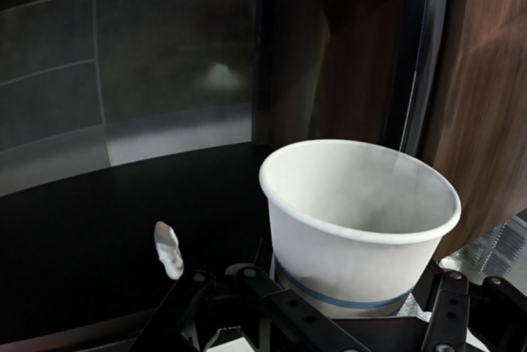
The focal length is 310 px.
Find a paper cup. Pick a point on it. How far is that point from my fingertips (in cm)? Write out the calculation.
Where the fingertips would meet: pixel (339, 250), depth ≈ 17.0 cm
Paper cup: pixel (348, 215), depth ≈ 18.0 cm
Forward = object depth - fingertip depth = 18.0 - 17.0 = 1.0 cm
Right of the fingertips ≈ 0.7 cm
Down from the fingertips ≈ -2.0 cm
Distance = sqrt(forward^2 + right^2 + down^2) = sqrt(1.0^2 + 0.7^2 + (-2.0)^2) = 2.3 cm
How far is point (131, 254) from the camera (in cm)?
26.4
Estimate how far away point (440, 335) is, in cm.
7.6
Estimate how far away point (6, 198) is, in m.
0.322
